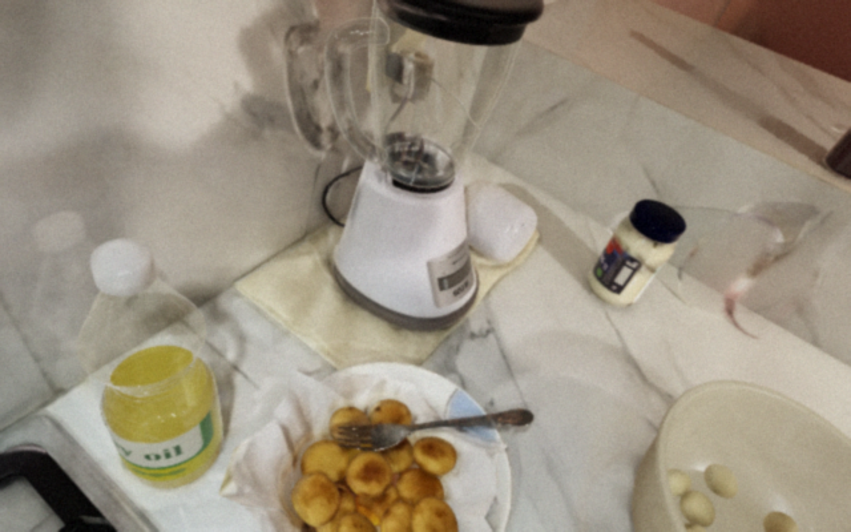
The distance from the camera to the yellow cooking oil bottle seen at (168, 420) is 0.365 meters.
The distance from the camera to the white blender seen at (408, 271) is 0.573 meters.
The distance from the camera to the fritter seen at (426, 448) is 0.486 meters.
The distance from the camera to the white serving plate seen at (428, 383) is 0.520 meters.
